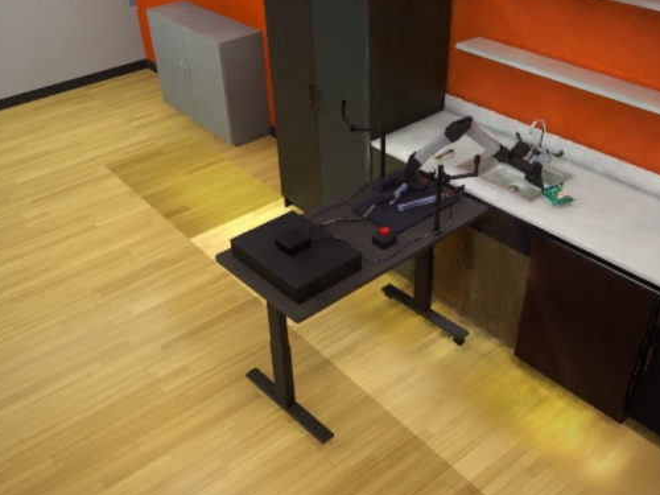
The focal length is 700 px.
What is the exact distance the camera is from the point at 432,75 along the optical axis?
4.059m

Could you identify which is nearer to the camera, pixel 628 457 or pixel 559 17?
pixel 628 457

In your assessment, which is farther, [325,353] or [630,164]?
[325,353]

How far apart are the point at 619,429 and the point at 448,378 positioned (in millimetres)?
845

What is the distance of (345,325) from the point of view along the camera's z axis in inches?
157.11

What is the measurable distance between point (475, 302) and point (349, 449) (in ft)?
3.598

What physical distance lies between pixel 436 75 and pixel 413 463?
2193 millimetres

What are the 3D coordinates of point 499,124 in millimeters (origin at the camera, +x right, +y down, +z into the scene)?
(966, -699, 3979)

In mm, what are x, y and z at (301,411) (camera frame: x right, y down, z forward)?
(-138, 795, 3392)

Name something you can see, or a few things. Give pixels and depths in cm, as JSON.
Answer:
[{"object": "dark brown rectangular panel", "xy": [595, 302], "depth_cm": 309.4}, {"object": "green chip bag", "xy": [561, 197], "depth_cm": 330.7}]

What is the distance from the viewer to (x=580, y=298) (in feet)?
10.352

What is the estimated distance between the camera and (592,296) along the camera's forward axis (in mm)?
3096

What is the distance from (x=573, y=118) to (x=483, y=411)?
156.1 centimetres

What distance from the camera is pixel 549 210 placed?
3.322m

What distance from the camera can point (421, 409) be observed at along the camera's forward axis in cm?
346.6

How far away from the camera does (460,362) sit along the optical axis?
12.210 feet

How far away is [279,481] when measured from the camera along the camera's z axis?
10.360 ft
